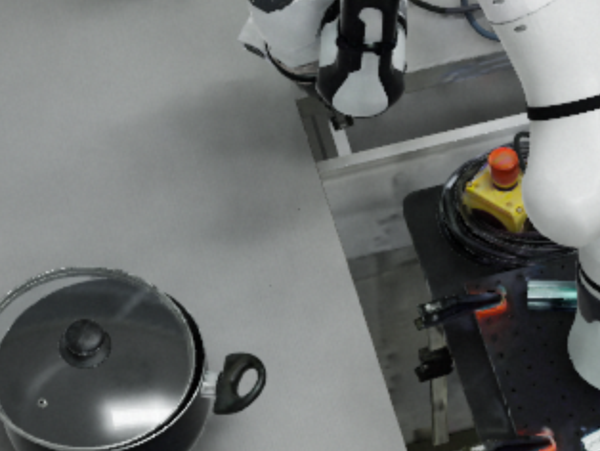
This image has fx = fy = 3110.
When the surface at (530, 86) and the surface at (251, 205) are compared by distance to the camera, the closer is the surface at (530, 86).
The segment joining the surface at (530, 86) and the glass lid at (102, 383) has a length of 2 ft.
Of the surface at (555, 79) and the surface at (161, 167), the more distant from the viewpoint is the surface at (161, 167).
